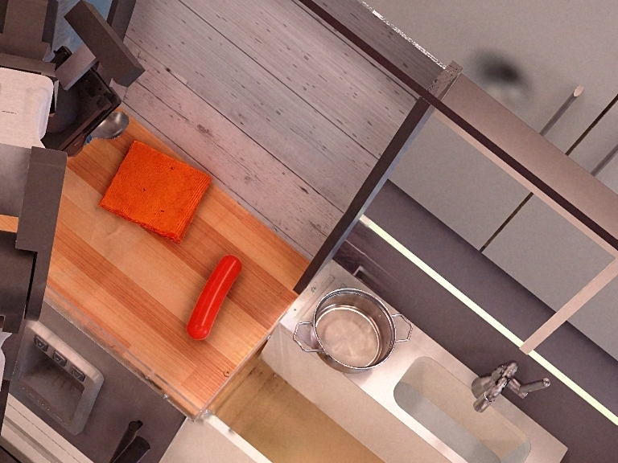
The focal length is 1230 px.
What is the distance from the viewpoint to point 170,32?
1320 mm

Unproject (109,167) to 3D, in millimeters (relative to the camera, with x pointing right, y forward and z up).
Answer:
(-230, 1422, 74)

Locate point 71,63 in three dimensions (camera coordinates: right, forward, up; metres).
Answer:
(-0.233, 1.205, 0.165)

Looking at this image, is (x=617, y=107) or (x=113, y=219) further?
(x=617, y=107)

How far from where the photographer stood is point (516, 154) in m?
1.15

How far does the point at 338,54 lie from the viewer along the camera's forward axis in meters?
1.19

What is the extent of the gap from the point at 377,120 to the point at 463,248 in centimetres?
98.5

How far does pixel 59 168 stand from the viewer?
883mm

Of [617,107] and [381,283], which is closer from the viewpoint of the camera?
[381,283]

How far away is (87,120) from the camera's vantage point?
123.3 cm

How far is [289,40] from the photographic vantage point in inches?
47.99

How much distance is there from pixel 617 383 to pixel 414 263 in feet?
3.00

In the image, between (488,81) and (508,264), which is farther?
(508,264)

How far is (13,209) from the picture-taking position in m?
0.92

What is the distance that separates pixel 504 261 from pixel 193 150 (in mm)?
831

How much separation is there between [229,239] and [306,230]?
0.301 feet

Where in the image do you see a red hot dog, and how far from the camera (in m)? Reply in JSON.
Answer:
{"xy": [224, 268], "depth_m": 1.372}

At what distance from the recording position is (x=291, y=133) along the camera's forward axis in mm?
1309

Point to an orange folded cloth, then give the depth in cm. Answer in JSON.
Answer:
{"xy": [150, 194], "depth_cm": 140.9}

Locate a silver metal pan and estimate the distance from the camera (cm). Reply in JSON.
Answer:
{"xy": [352, 345], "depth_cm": 137.9}
